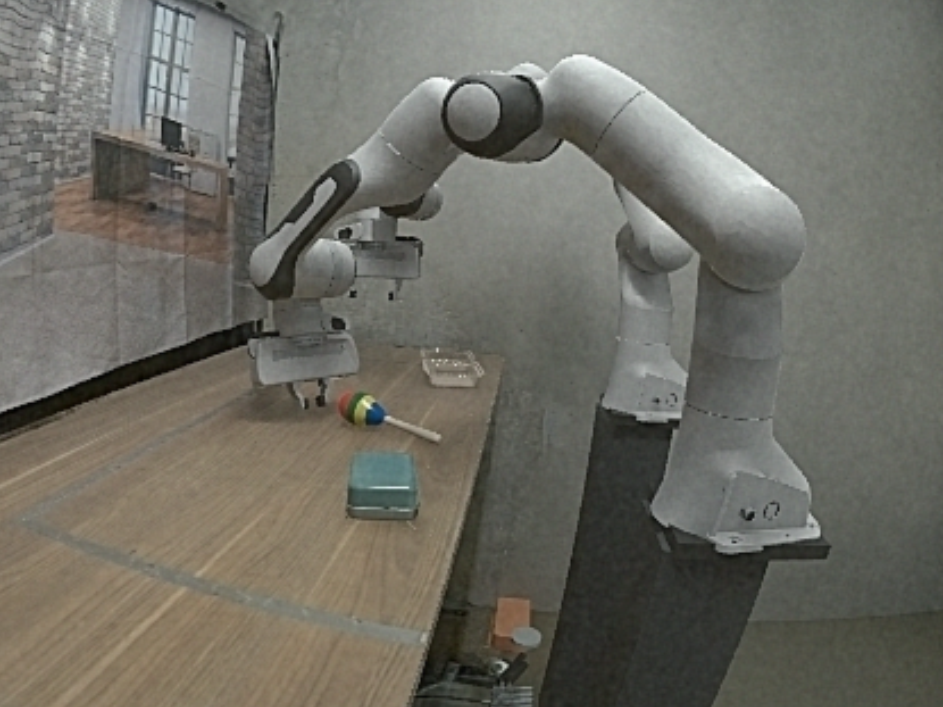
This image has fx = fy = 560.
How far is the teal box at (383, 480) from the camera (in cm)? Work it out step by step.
Real size ≈ 7.8 cm
Edges: (348, 480), (417, 480)
Size in pixels = 417 - 348 = 69 px
Distance from the camera = focal length × real size / size in pixels = 560 × 7.8 / 69 = 63.3 cm
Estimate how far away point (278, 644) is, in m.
0.39
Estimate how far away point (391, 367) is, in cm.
140.6
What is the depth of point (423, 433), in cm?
87.5
